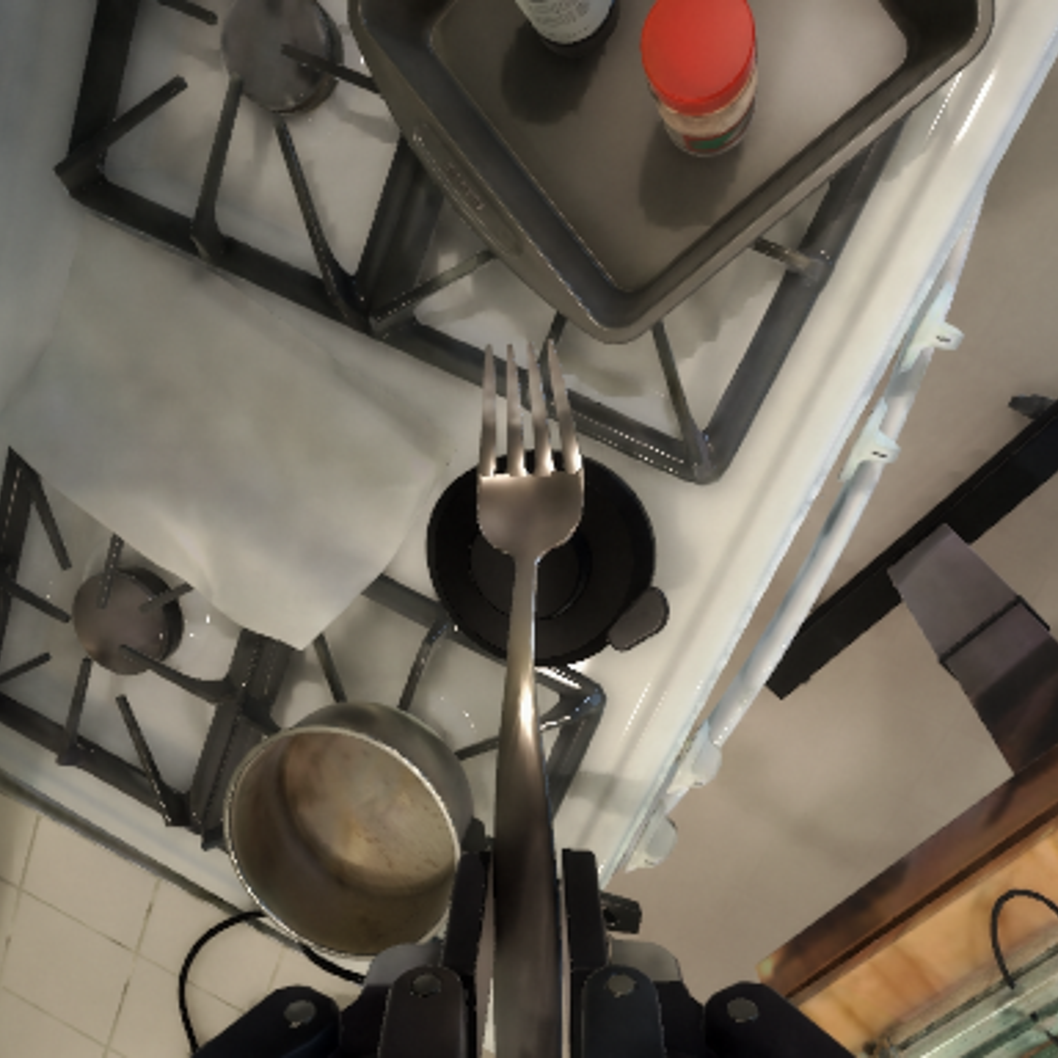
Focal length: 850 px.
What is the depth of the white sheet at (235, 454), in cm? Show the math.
Real size ≈ 28.2 cm
Edge pixels: (55, 329), (390, 561)
Size in pixels = sqrt((390 - 55)^2 + (561 - 329)^2) = 407 px
Distance = focal length * real size / size in pixels = 850 * 28.2 / 407 = 58.9 cm
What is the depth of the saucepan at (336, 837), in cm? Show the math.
Real size ≈ 16.0 cm
Edge pixels: (237, 873), (470, 790)
Size in pixels = sqrt((470 - 237)^2 + (873 - 790)^2) = 247 px
Distance = focal length * real size / size in pixels = 850 * 16.0 / 247 = 55.1 cm
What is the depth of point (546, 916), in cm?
17.8
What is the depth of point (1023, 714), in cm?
72.0
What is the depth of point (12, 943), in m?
0.713
